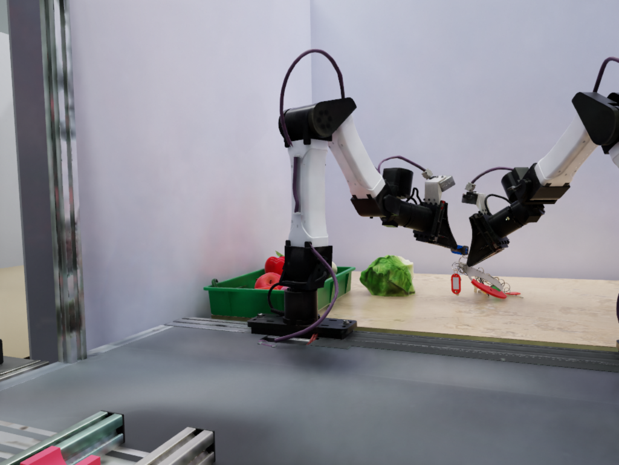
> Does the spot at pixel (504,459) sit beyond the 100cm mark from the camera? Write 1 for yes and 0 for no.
0
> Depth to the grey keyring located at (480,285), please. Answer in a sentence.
The estimated depth of the grey keyring located at (480,285) from the camera is 115.9cm.
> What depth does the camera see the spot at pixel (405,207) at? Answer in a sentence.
The spot at pixel (405,207) lies at roughly 110.8cm from the camera.
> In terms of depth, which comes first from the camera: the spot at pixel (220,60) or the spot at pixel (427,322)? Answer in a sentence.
In this photo, of the spot at pixel (220,60) and the spot at pixel (427,322), the one closer to the camera is the spot at pixel (427,322).
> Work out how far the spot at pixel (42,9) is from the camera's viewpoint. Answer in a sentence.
The estimated depth of the spot at pixel (42,9) from the camera is 74.3cm.
